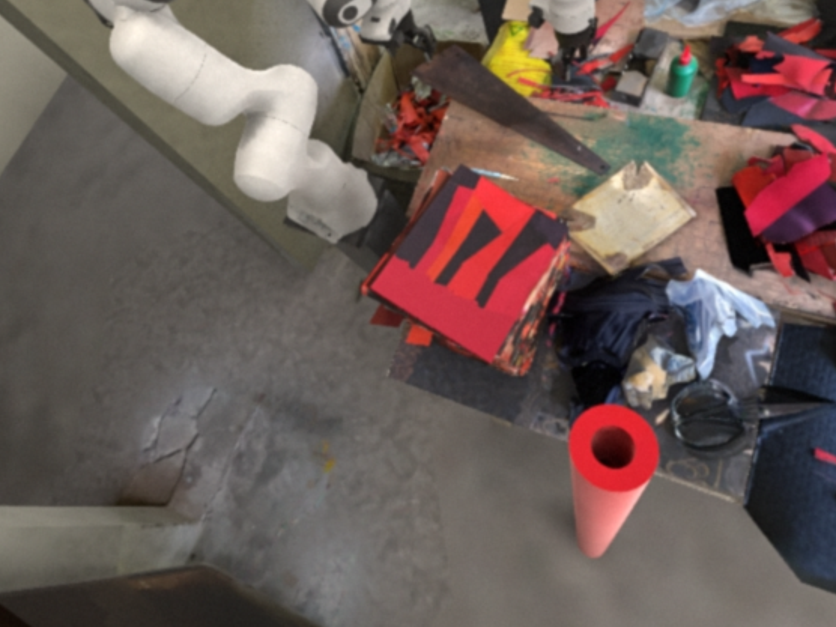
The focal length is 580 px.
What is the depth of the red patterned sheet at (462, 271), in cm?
99.4
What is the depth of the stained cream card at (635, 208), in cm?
116.5
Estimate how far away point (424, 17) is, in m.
2.927
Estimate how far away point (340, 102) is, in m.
2.194
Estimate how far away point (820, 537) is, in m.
0.938
